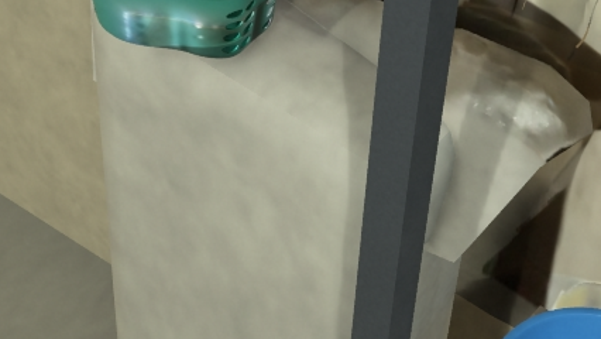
[request] Calculate the distance from pixel [517, 81] to pixel [488, 82]. In m, please. Digits only.
[reply] 0.03
[request] What distance separates pixel [488, 82] from the camera? In m, please. Digits only.
[reply] 1.61
[request] In this picture, how far from the camera is the green plastic basket seen at [148, 24]? In m, please. Digits only.
[reply] 1.66
